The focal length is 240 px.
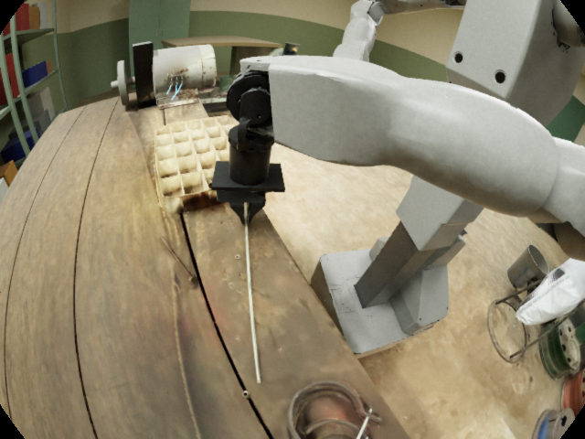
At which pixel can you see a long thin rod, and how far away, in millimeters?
[254, 349], 261 millimeters

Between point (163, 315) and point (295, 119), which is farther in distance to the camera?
point (163, 315)

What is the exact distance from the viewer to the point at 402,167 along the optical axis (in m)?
0.197

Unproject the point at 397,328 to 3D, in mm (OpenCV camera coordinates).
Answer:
(456, 476, 896)

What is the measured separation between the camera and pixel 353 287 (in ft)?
3.353

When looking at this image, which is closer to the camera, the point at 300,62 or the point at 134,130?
the point at 300,62

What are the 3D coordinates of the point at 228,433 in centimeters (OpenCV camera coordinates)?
(-7.2, 24.0, 18.4)

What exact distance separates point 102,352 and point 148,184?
34.3 cm

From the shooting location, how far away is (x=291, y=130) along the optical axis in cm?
22.3

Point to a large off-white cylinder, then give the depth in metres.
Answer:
[167,69], 0.638 metres

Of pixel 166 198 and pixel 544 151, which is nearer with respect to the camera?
pixel 544 151

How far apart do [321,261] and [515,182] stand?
0.995 meters

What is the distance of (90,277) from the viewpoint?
10.73 inches

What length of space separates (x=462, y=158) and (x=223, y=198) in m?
0.291

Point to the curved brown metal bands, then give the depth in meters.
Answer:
(310, 427), 0.185 meters

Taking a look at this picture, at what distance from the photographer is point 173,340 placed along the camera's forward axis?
0.250 metres

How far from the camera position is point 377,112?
0.549 feet

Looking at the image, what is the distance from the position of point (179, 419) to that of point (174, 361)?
0.074 meters

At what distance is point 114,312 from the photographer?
0.823ft

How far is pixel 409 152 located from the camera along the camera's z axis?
17.4 cm
